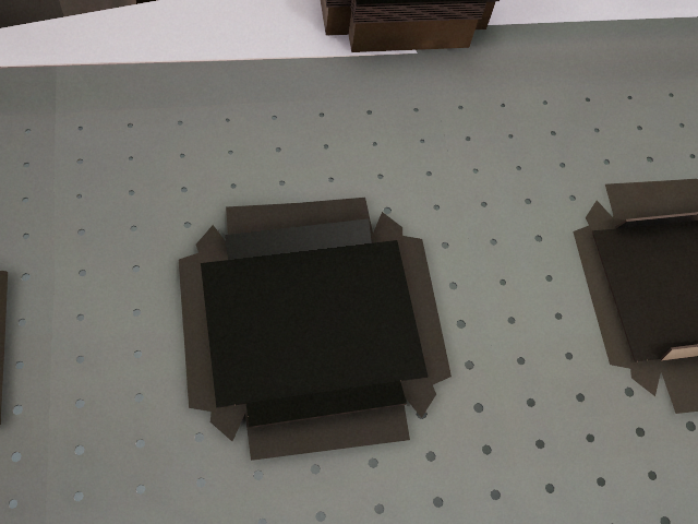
1. Tell me the distance between the camera and the black box blank at (295, 324).
approx. 472 mm
2. Give me the depth of point (652, 443).
approx. 464 mm
3. How distant is point (652, 443) from the black box blank at (295, 324)?
approx. 213 mm
4. What distance is there between point (300, 212) and point (513, 486)?
approx. 202 mm
